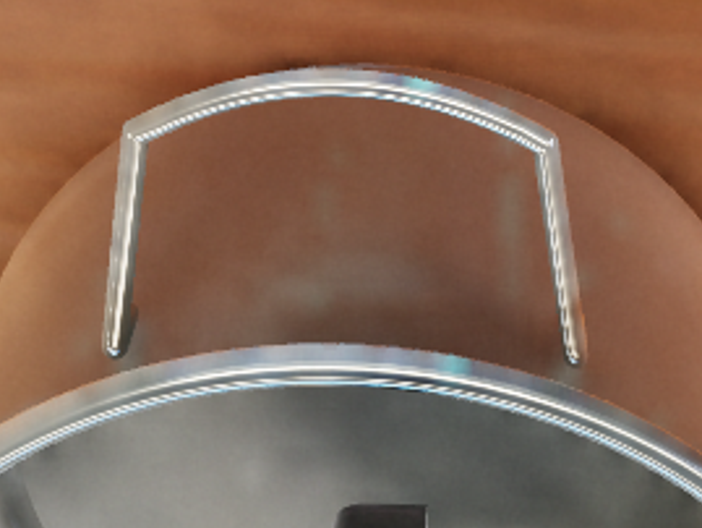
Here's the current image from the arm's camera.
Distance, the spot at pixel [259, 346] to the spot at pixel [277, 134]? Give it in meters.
Around 0.041 m, point to point.
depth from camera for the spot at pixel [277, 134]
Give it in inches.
Approximately 7.6 in.
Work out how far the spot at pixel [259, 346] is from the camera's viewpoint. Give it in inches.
Approximately 6.2 in.
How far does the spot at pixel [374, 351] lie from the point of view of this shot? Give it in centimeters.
The camera is 15.0 cm from the spot at pixel [374, 351].
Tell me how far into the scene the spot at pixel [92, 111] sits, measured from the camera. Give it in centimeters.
That's 21.7 cm.
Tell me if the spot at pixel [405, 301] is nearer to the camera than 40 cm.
yes
